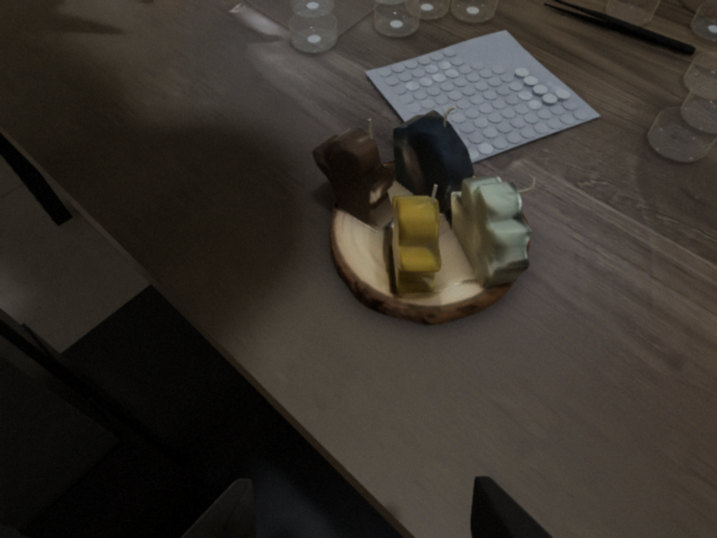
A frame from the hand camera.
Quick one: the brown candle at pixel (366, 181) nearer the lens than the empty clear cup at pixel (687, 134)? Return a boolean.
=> True
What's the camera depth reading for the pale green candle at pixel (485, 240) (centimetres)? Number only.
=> 23.8
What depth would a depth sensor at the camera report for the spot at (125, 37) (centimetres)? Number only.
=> 40.0
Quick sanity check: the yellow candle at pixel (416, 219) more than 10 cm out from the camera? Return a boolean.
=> True
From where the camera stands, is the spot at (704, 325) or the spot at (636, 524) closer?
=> spot at (636, 524)
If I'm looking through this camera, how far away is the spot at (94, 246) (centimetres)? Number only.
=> 120.7
